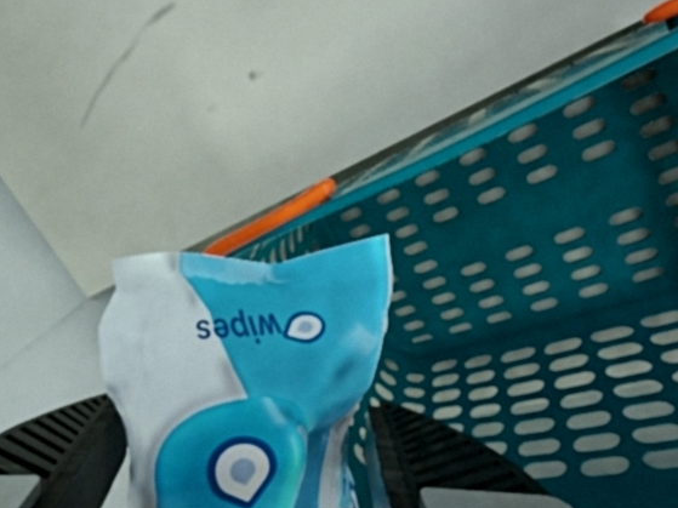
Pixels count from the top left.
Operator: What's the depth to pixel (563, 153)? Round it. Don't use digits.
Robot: Sixteen inches
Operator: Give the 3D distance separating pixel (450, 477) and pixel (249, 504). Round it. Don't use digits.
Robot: Two inches
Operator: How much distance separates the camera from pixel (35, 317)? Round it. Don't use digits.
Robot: Twelve inches
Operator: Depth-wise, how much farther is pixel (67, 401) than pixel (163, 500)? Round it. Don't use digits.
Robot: Eight inches
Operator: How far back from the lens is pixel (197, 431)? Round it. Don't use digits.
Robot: Five inches
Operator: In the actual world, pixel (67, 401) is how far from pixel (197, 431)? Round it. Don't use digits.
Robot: Ten inches
